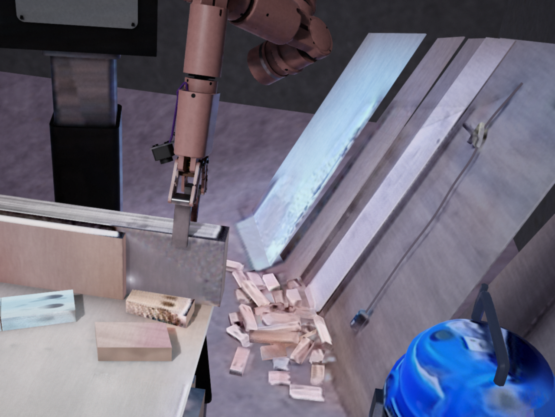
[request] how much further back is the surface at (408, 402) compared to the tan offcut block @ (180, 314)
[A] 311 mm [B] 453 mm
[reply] [B] 453 mm
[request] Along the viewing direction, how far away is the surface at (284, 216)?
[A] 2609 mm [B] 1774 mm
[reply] [A] 2609 mm
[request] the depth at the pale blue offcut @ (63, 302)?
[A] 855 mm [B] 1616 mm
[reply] [A] 855 mm
